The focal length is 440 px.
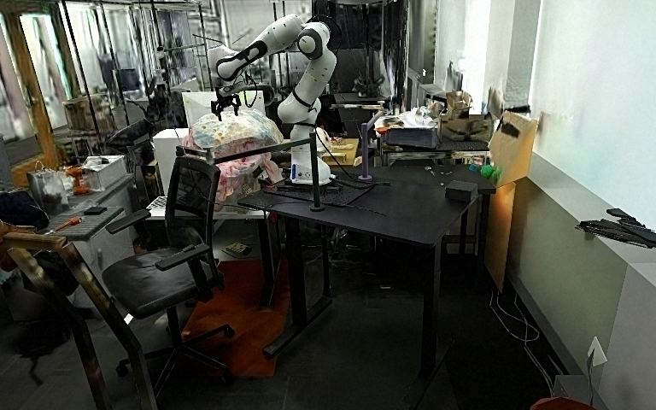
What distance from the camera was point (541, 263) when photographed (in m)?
2.487

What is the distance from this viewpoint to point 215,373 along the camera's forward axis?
2.315m

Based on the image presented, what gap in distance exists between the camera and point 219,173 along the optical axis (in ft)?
6.595

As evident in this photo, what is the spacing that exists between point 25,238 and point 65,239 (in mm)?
118

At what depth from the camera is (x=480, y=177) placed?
2767mm

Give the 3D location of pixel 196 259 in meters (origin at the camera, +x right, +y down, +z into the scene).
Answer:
(-0.579, 0.239, 1.930)

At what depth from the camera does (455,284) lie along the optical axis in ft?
9.822

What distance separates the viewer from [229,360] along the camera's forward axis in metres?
2.401

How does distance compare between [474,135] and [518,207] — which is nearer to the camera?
[518,207]

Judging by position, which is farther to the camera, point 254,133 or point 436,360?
point 254,133

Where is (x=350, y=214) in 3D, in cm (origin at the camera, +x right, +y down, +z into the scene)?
(9.5, 4.1, 182.7)

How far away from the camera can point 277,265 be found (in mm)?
3275

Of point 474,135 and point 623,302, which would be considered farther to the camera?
point 474,135

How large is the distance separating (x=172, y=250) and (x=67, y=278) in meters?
0.618

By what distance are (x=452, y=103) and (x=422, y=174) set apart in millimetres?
693

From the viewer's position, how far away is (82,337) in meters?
1.576

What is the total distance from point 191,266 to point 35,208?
143.7 cm
